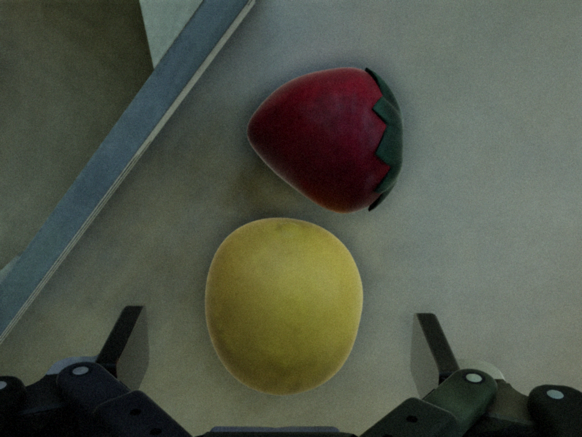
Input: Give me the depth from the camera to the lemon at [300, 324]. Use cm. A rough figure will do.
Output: That's 19 cm.
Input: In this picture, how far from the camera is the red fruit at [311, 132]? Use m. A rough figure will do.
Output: Roughly 0.19 m.
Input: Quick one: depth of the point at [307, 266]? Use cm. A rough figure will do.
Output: About 20 cm from the camera.
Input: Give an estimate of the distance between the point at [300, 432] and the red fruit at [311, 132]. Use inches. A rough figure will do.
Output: 3 in or so.
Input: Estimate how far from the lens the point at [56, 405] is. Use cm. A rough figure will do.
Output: 16 cm.
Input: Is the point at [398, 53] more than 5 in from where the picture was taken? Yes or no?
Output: Yes
